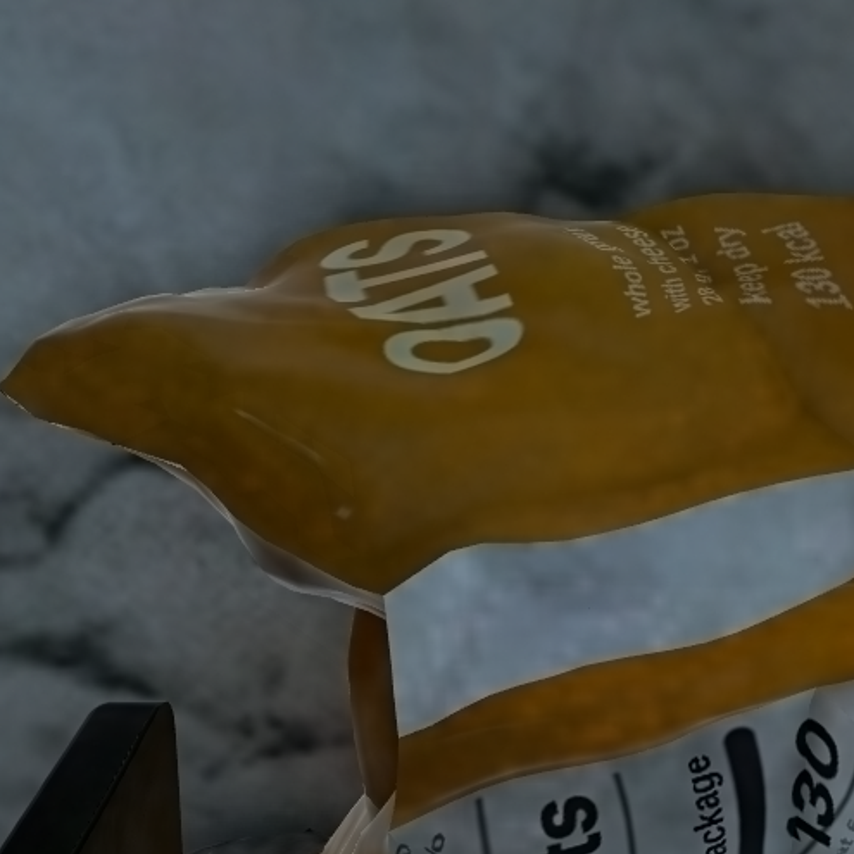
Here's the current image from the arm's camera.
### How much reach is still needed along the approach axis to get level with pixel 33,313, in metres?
0.039 metres.

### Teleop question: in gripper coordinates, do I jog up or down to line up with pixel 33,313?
Up.

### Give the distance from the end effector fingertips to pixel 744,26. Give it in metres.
0.080 metres.

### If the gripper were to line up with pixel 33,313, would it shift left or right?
Left.

